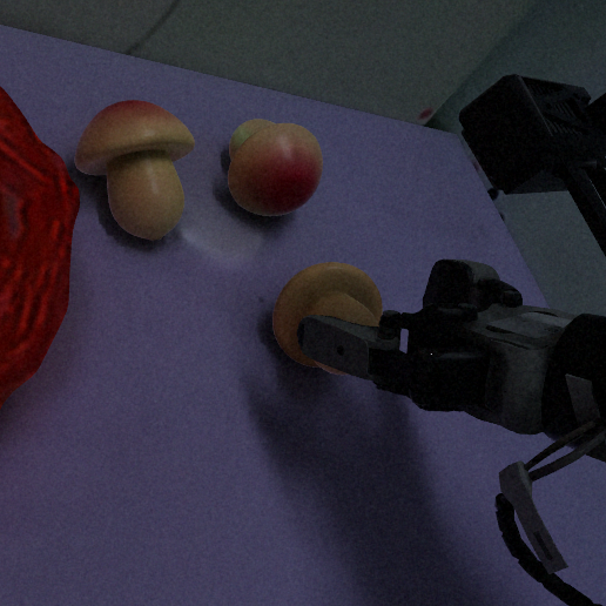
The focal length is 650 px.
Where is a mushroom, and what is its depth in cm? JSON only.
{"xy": [154, 200], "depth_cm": 35.0}
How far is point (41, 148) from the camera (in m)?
0.29
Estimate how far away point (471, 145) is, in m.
0.25
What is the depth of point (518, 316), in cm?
29.9
